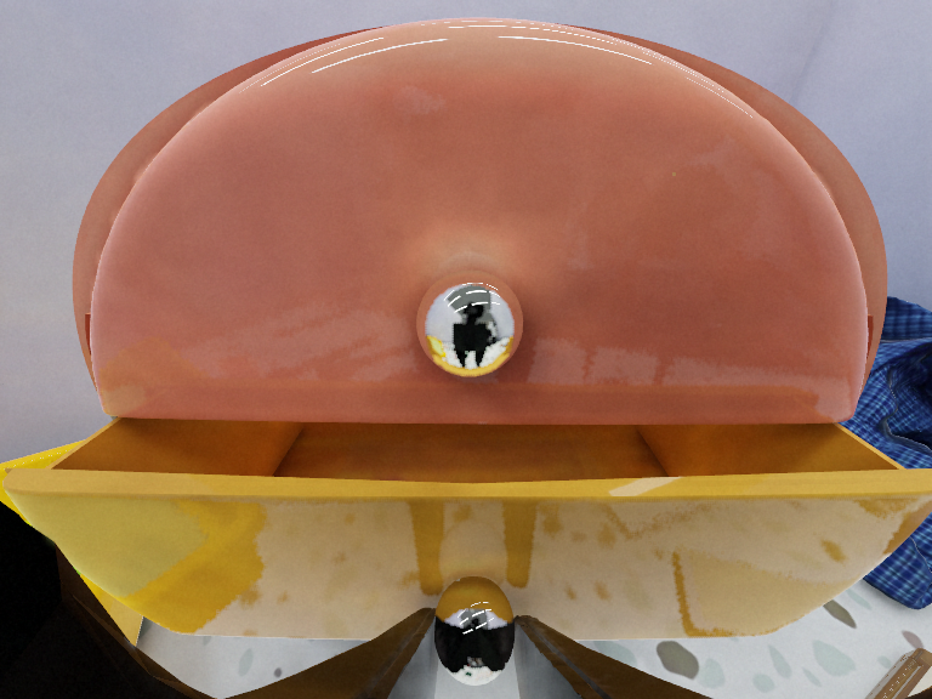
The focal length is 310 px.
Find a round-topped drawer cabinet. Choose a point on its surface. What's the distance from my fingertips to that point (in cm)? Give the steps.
Where the fingertips would meet: at (473, 605), depth: about 8.6 cm
Round-topped drawer cabinet: at (703, 290), depth: about 6.5 cm
Forward = object depth - fingertip depth = 6.5 - 8.6 = -2.1 cm
Right of the fingertips: about 4.9 cm
Down from the fingertips: about -8.5 cm
Total distance = sqrt(forward^2 + right^2 + down^2) = sqrt((-2.1)^2 + 4.9^2 + (-8.5)^2) = 10.0 cm
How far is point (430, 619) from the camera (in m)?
0.074
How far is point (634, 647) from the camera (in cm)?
17.5
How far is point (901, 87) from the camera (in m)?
0.331
